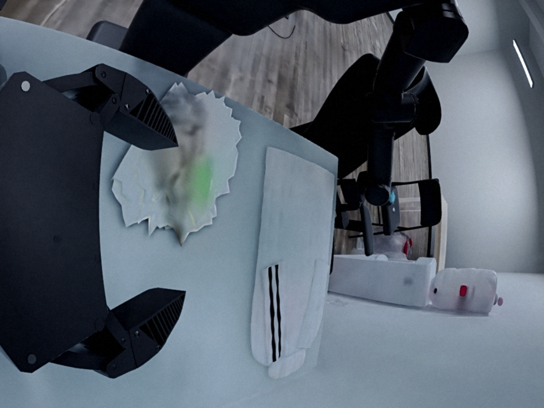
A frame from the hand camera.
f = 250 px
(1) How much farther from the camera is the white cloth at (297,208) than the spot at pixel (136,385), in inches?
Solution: 9.7 inches
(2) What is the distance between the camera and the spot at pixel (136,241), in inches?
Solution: 12.6 inches
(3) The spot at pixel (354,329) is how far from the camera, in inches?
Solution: 39.5 inches
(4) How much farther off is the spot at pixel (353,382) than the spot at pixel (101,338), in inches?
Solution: 18.0 inches
